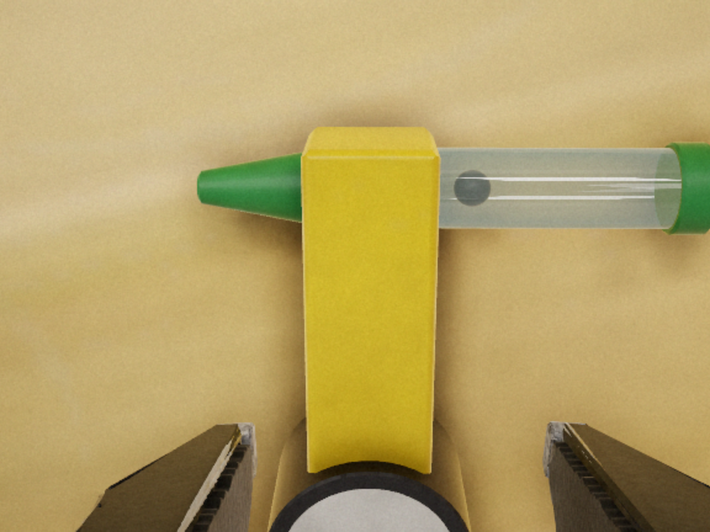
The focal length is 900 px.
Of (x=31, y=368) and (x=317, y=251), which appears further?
(x=31, y=368)

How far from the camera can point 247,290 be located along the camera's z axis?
0.112 meters

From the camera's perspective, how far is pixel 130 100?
10.5cm

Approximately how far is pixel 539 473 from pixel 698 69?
5.5 centimetres

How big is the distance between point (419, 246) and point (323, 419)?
2.2 centimetres

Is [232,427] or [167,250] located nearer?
[232,427]

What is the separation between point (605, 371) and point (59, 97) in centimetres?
7.5

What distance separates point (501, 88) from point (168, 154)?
0.131ft

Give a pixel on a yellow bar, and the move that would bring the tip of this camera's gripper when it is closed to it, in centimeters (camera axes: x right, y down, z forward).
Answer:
(411,480), offset (0.2, 0.7, 1.1)

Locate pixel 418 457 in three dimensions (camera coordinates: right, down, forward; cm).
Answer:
(0.7, 2.1, 10.0)

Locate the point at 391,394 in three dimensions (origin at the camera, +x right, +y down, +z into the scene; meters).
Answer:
(0.004, 0.014, 0.097)

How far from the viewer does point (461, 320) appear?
0.113 m

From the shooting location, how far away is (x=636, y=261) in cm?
11.0

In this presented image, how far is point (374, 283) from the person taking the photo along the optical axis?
93mm

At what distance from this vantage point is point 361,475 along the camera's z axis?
3.85 inches

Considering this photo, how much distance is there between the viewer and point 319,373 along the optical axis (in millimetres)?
97

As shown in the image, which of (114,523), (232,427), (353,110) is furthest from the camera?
(353,110)

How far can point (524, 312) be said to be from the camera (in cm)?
11.2
